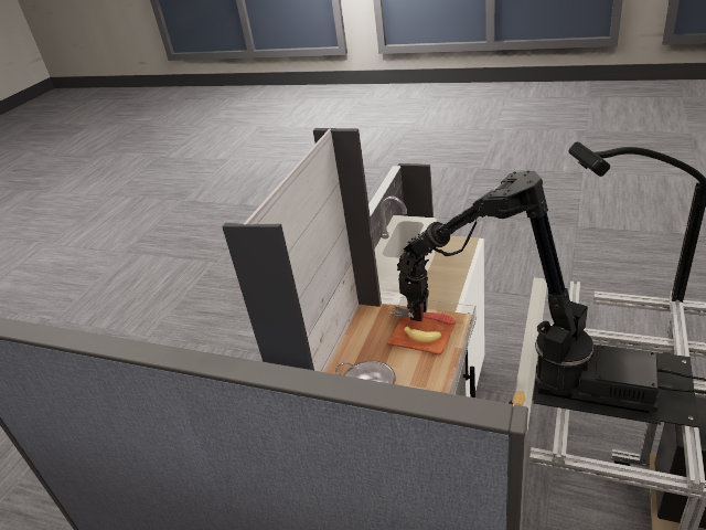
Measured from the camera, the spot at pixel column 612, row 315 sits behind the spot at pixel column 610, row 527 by 0.60 metres.
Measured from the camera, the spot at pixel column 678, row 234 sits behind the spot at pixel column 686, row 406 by 1.40 metres.
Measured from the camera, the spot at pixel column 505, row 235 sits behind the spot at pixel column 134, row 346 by 1.60 metres.
